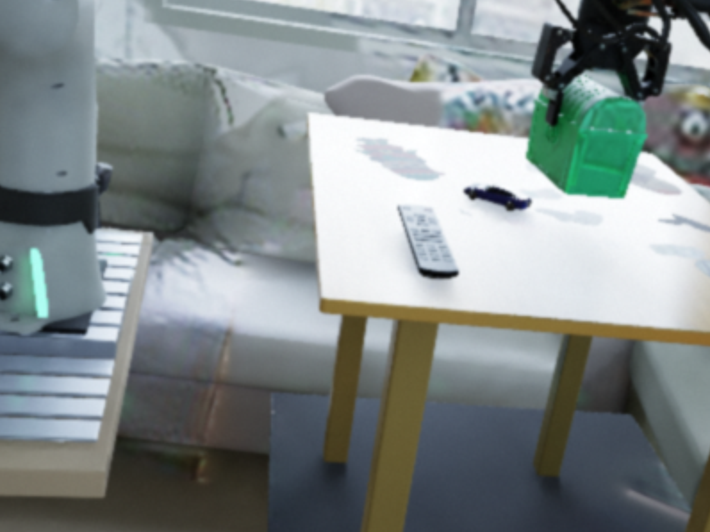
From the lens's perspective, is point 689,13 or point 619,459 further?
point 619,459

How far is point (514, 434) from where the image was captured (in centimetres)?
166.4

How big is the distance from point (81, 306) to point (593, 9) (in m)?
0.62

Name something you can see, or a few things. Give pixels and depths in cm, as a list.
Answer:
- toy car (511, 202): 108.9 cm
- black remote (430, 240): 93.0 cm
- green treasure chest (591, 125): 101.5 cm

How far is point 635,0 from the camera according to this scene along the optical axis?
36.71 inches

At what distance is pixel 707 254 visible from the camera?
1046 millimetres

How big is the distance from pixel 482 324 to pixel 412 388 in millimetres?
99

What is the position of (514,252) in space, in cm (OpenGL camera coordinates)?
(15.7, 1.3, -97.7)

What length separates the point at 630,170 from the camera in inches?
41.12

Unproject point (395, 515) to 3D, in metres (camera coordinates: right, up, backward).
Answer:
(0.038, -0.237, -0.945)

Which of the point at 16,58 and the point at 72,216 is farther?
the point at 72,216

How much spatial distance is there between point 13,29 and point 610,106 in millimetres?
572

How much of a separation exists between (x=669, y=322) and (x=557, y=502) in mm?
702

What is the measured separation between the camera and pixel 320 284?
849 millimetres

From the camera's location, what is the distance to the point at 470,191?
1112mm

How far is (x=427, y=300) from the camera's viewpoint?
84.3 centimetres

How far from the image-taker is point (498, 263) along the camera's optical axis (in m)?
0.94

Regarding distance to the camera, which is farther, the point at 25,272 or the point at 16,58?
the point at 25,272
